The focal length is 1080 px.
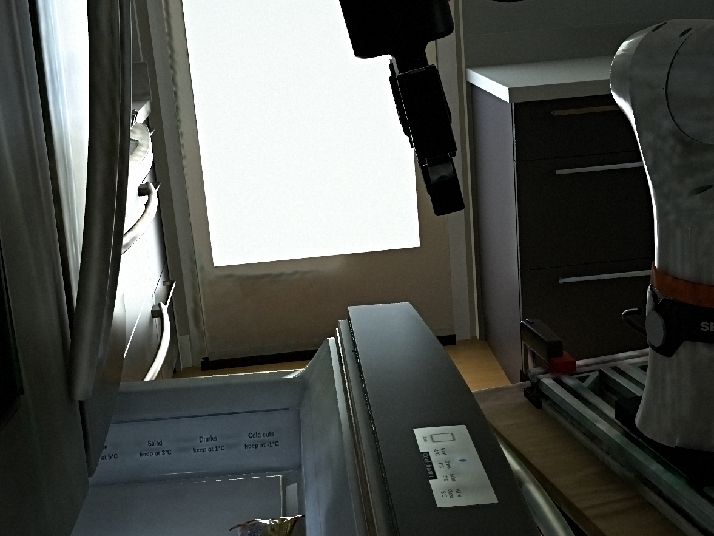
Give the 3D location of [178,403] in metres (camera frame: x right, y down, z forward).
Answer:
(-0.206, 0.156, 1.243)

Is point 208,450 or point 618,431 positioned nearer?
point 618,431

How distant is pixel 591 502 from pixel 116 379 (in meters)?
0.473

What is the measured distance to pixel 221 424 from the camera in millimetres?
1225

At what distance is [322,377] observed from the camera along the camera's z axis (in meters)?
1.205

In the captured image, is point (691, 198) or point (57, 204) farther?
point (691, 198)

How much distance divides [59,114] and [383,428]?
38.1cm

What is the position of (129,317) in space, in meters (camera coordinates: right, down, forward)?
(-0.495, 0.107, 2.350)

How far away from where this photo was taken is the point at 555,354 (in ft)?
4.173

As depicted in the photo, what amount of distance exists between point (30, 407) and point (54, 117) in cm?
23.7

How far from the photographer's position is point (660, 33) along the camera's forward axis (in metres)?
0.993

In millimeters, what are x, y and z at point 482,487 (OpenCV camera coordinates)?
(97, 169, 833)

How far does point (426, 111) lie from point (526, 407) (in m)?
0.630

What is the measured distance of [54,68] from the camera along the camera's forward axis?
831mm

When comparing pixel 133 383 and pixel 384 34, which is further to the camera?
pixel 133 383

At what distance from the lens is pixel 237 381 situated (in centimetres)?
127.7

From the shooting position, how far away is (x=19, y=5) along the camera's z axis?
730 millimetres

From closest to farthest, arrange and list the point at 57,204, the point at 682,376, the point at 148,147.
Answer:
the point at 57,204
the point at 682,376
the point at 148,147

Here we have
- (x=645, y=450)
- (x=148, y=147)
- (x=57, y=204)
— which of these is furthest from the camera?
(x=148, y=147)

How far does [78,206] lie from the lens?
893mm

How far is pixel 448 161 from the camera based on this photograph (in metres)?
0.740

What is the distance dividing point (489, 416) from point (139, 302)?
142.8 cm

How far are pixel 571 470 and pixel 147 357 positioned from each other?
163.4 centimetres
